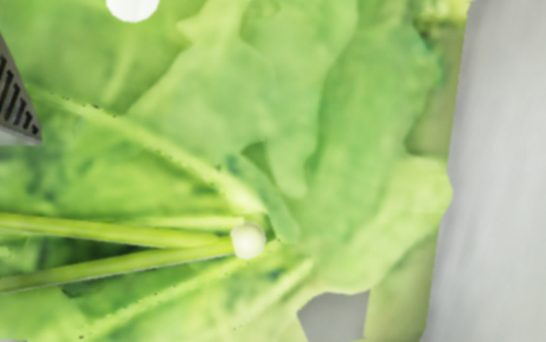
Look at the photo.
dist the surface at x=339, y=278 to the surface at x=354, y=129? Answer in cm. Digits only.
4.3
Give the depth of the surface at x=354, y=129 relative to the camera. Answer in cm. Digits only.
24.9
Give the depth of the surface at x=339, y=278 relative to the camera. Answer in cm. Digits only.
24.6
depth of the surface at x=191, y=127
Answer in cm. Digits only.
22.9
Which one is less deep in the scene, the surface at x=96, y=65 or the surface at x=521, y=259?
surface at x=521, y=259
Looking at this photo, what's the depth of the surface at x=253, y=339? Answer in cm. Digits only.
23.9
